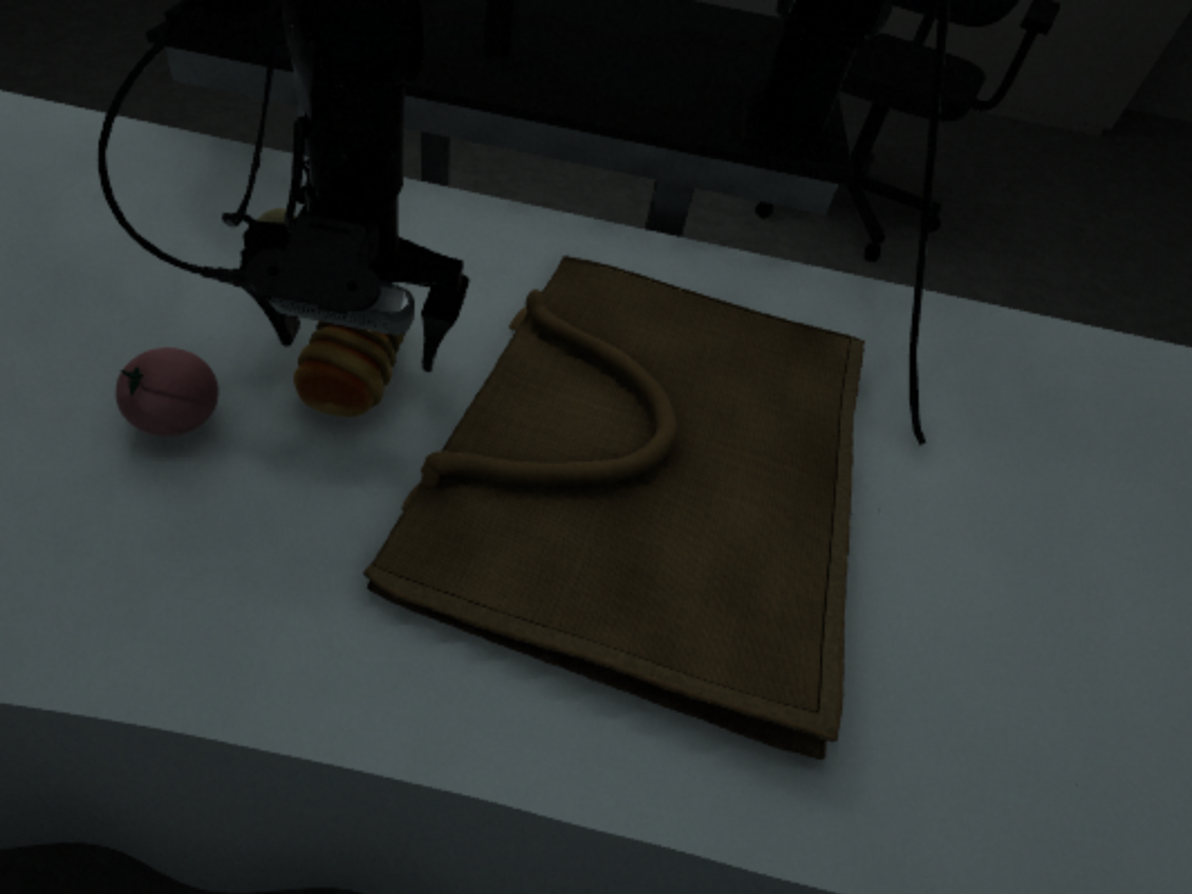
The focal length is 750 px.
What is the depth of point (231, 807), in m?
0.430
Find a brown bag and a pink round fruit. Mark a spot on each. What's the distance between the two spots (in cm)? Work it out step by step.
Brown bag: at (720, 494), depth ≈ 52.5 cm
Pink round fruit: at (178, 406), depth ≈ 48.9 cm
Difference in the image plane ≈ 36.6 cm
Depth difference = 52.5 − 48.9 = 3.6 cm
Straight-line distance = √(difference in the image plane² + depth difference²) = √(36.6² + 3.6²) = 36.8 cm
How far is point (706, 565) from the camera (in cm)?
48.0
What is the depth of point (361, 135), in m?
0.425
